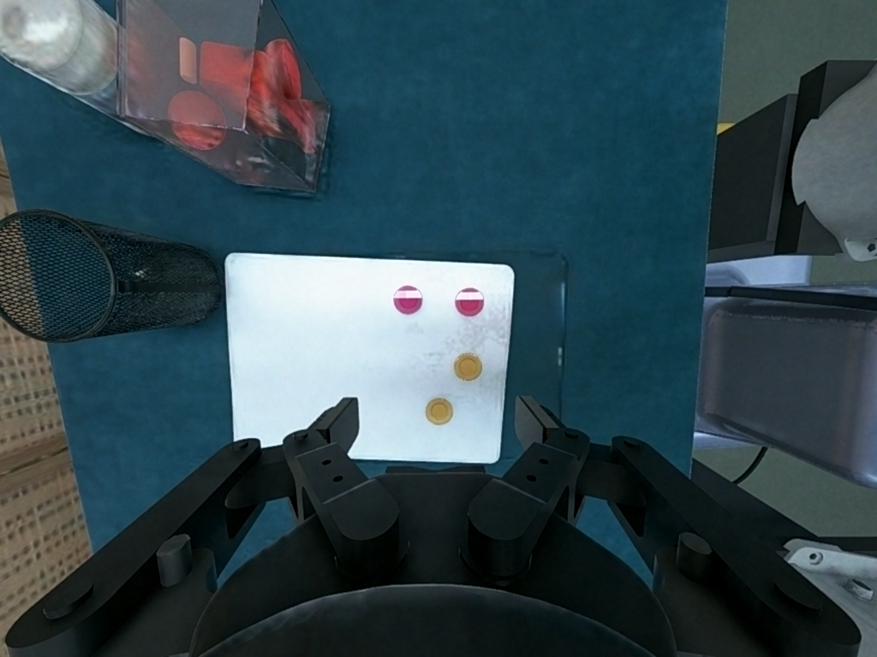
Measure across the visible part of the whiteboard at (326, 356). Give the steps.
Physical size ≈ 29.8 cm
Opposite edges: (229, 352), (506, 364)
Size in the image = √((506 - 229)² + (364 - 352)²) = 277 px
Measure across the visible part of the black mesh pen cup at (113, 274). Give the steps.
Physical size ≈ 8.0 cm
Opposite edges: (113, 226), (113, 335)
Size in the image = 335 - 226 = 109 px
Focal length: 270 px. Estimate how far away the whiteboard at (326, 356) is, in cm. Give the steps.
Distance from the camera = focal length × physical size / size in the image = 270 × 29.8 / 277 = 29.0 cm
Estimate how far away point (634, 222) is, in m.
0.273
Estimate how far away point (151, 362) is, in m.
0.289
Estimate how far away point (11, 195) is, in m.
0.501
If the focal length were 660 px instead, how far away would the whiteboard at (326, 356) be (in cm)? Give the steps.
Distance from the camera = focal length × physical size / size in the image = 660 × 29.8 / 277 = 71.0 cm
